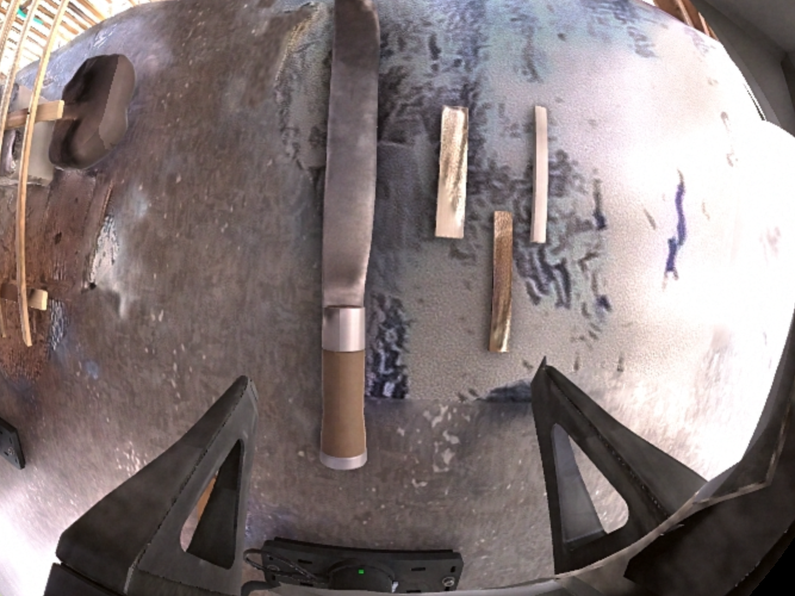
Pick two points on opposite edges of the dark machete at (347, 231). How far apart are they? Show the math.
Physical size ≈ 3.7 cm
Edge pixels: (323, 230), (371, 232)
Apparent size = √((371 − 323)² + (232 − 230)²) = 48 px
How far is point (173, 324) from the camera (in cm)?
27.7
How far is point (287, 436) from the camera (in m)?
0.269
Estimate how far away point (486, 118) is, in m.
0.276
